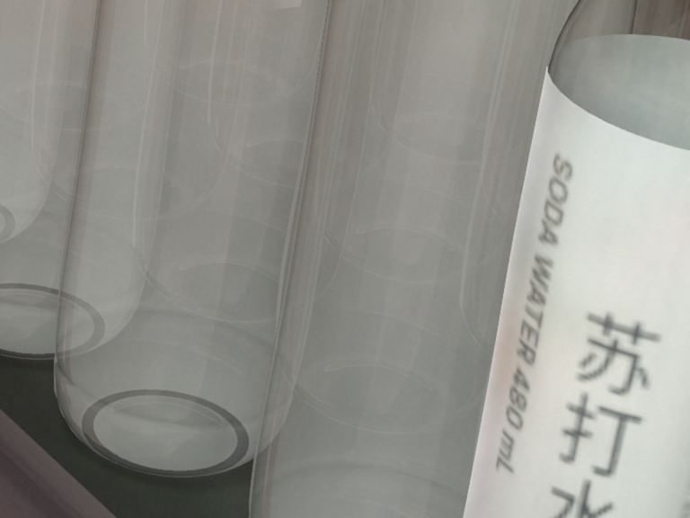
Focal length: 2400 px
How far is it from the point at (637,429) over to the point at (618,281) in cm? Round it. 3 centimeters
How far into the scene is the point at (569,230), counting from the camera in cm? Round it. 45 centimeters
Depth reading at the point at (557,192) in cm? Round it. 45 centimeters
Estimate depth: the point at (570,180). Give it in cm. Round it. 45 centimeters
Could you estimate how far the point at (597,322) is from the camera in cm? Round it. 45 centimeters
